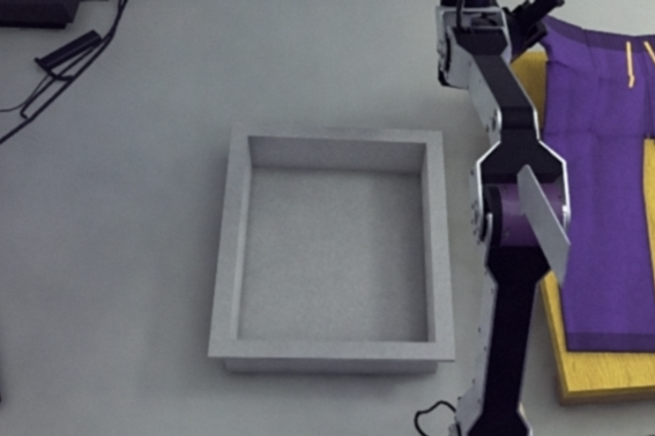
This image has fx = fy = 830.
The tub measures 28 centimetres across.
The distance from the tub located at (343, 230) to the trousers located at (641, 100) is 45 centimetres.
